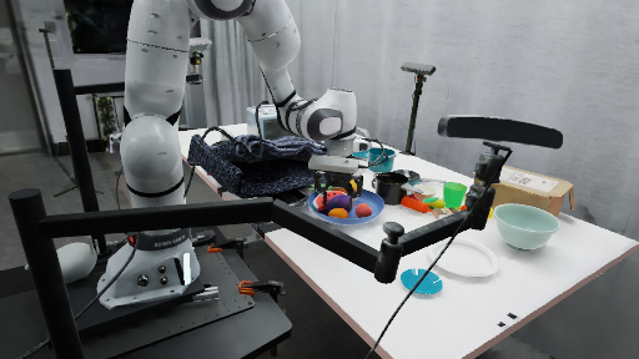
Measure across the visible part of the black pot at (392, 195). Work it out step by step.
Physical size ≈ 14.3 cm
Edge pixels: (375, 188), (419, 188)
Size in the image = 419 - 375 = 44 px
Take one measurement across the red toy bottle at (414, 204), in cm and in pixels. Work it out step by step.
Physical size ≈ 10.7 cm
Edge pixels: (402, 200), (433, 211)
Size in the image = √((433 - 402)² + (211 - 200)²) = 33 px
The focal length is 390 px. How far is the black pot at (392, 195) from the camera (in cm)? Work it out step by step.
Distance = focal length × physical size / size in the image = 390 × 14.3 / 44 = 126.8 cm
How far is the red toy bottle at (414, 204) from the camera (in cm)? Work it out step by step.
Distance = focal length × physical size / size in the image = 390 × 10.7 / 33 = 126.5 cm
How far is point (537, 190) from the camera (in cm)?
119.3
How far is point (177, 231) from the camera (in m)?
0.85
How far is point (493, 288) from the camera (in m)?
0.92
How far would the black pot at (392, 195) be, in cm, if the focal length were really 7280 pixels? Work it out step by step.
Distance = focal length × physical size / size in the image = 7280 × 14.3 / 44 = 2366.0 cm
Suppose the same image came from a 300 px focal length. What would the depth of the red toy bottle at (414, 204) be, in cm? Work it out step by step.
Distance = focal length × physical size / size in the image = 300 × 10.7 / 33 = 97.3 cm
